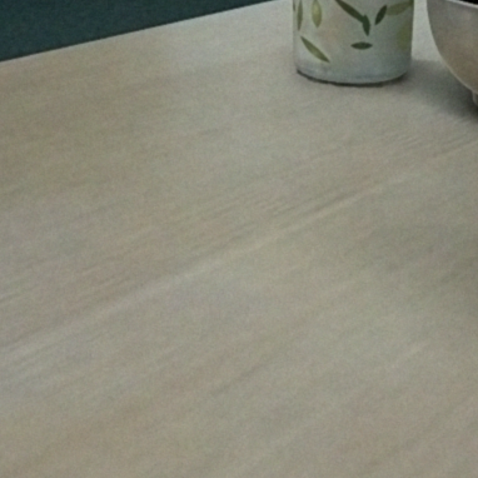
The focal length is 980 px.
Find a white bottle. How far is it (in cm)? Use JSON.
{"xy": [372, 28], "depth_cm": 51.7}
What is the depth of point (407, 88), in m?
0.53
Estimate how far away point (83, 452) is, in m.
0.25
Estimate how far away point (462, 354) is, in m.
0.30
